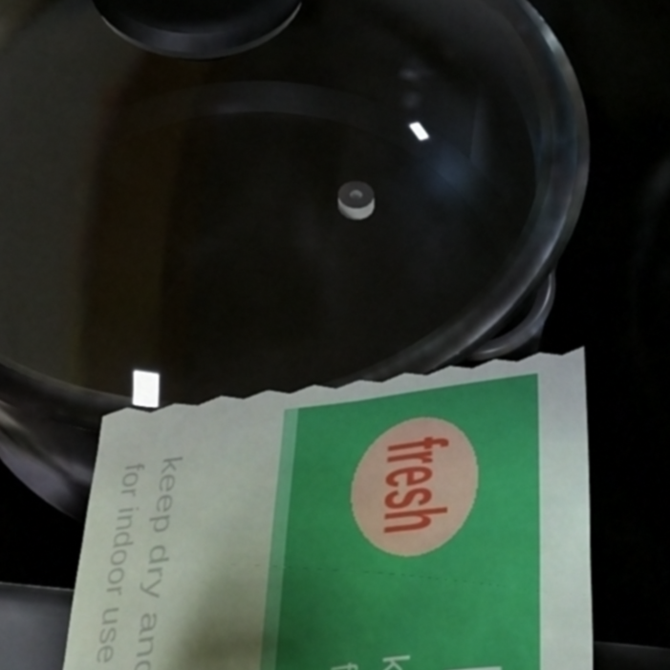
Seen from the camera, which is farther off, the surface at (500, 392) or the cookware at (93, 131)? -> The cookware at (93, 131) is more distant.
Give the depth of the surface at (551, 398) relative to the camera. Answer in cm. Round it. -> 13cm from the camera.
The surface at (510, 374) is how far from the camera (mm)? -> Close to 130mm.
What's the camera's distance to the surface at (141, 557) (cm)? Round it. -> Maybe 12cm.
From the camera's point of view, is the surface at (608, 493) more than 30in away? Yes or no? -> No
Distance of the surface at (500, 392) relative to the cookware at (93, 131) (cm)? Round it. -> I get 19cm.
